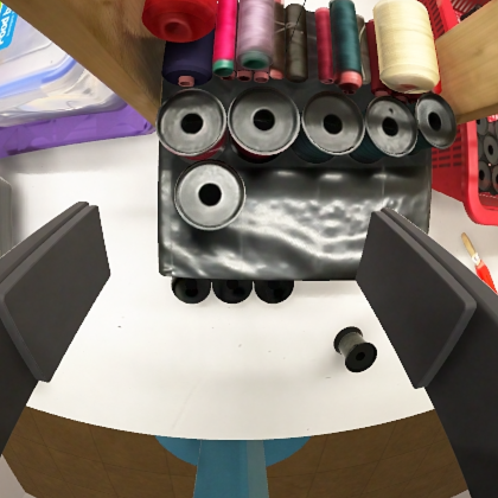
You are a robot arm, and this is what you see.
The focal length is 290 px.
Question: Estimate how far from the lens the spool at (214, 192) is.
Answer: 153 mm or so.

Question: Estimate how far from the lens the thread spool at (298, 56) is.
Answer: 131 mm or so.

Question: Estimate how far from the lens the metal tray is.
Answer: 209 mm or so.

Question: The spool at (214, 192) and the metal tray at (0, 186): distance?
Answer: Roughly 210 mm in a straight line.

